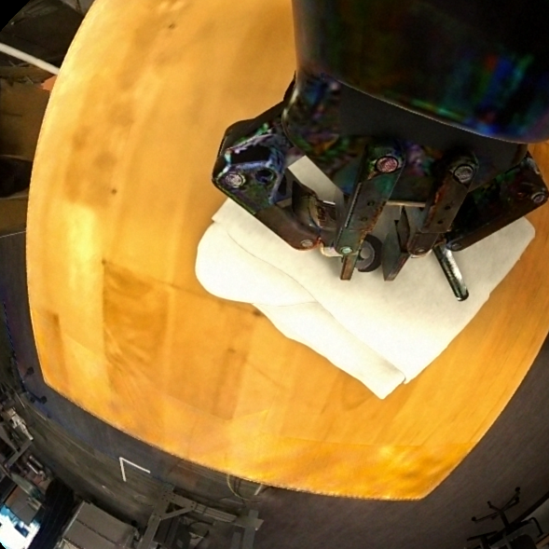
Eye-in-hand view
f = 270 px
Going straight from the pen seen at x=461, y=287 to the point at x=534, y=248 covers 111 millimeters.
The direct distance between the point at x=49, y=247 and the point at x=150, y=391 works out to 193 millimeters.
From the viewpoint of this photo, the pen seen at x=461, y=287 is 151 millimeters away.
Looking through the camera, the point at x=49, y=247 is about 226 millimeters away.
The distance separating the point at x=290, y=66 and the point at x=138, y=338 is roughly 266 millimeters.
The photo places the point at x=290, y=66 at a depth of 160 millimeters.
The point at x=54, y=105 sits 187 millimeters from the camera.
Seen from the camera, the point at x=138, y=338 lies at a depth of 234 millimeters.
